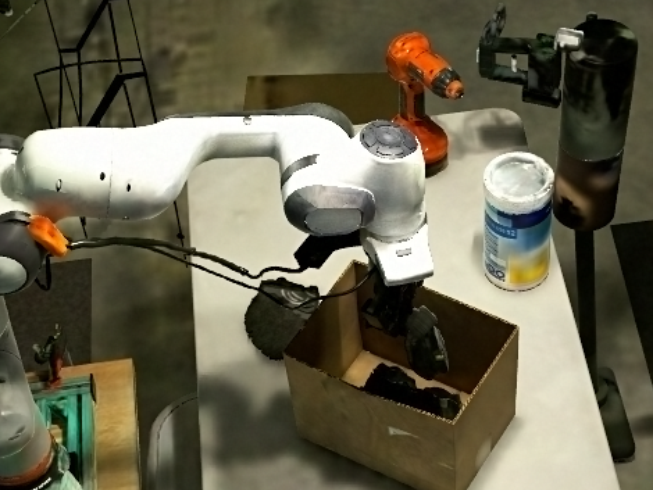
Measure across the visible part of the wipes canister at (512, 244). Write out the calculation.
True span ≈ 10.4 cm
Edge pixels: (483, 244), (550, 244)
Apparent span = 550 − 483 = 67 px
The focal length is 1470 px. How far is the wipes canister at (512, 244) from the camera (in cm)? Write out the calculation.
Distance = focal length × true span ÷ apparent span = 1470 × 10.4 ÷ 67 = 228.2 cm
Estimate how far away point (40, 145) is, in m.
1.71
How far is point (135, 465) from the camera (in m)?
2.39
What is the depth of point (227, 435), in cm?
224.0
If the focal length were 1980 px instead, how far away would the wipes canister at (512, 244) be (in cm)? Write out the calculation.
Distance = focal length × true span ÷ apparent span = 1980 × 10.4 ÷ 67 = 307.3 cm
